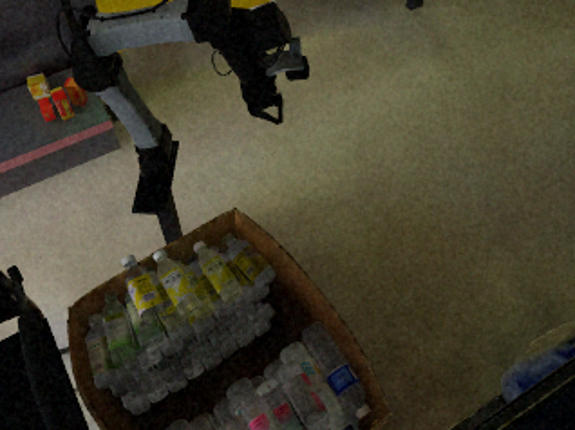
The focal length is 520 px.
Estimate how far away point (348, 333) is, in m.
1.147
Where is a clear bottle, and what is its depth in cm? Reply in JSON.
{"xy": [344, 378], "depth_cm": 114.4}
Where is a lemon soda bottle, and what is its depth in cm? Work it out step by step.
Position in the image: (185, 293)
Endpoints: (157, 251), (193, 314)
Size in the image = √((193 - 157)² + (314 - 251)²) = 73 px
Actual size ≈ 17.0 cm
Depth = focal length · actual size / size in the image = 520 · 17.0 / 73 = 121.1 cm
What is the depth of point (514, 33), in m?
2.371
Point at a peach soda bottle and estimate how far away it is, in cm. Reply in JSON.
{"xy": [255, 405], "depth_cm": 102.5}
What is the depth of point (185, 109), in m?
2.111
